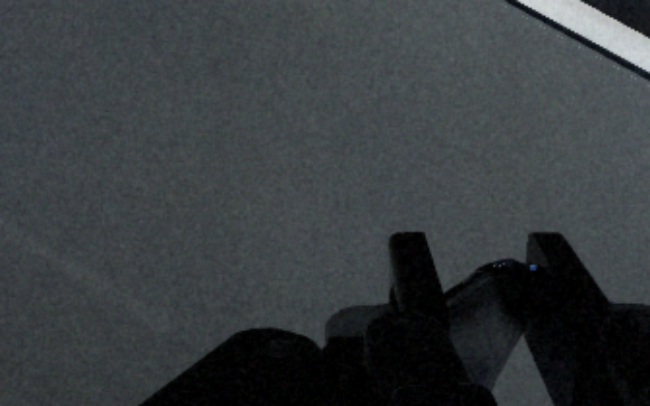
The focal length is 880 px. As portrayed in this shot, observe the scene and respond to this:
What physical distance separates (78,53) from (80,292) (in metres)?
0.095

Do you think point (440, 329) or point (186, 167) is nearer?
point (440, 329)

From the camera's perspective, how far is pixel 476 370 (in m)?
0.171

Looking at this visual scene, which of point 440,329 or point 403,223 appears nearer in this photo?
point 440,329

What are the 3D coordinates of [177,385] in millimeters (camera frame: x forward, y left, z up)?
(109, 18, -23)

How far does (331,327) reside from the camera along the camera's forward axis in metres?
0.136

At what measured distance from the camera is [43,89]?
0.346 metres

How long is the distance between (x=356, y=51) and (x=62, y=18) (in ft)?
0.387

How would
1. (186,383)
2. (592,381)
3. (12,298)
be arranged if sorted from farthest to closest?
(12,298) > (592,381) > (186,383)

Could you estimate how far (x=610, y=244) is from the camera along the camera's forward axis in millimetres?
340

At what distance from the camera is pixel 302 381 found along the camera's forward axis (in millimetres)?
114

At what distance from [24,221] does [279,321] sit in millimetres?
105

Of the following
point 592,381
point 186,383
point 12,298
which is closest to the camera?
point 186,383

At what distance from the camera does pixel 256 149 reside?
344 millimetres

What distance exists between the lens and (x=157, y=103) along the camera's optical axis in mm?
346

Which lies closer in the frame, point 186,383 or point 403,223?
point 186,383

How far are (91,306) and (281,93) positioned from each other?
0.358ft

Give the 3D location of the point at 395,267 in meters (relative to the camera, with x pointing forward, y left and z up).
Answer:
(0.152, -0.012, -0.011)

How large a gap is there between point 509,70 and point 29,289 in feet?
0.671

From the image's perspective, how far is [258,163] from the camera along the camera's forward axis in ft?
1.125

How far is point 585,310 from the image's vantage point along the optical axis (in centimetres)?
13.4

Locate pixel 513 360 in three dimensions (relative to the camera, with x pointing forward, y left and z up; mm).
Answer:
(332, -71, -59)

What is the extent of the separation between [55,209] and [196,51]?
0.271 ft
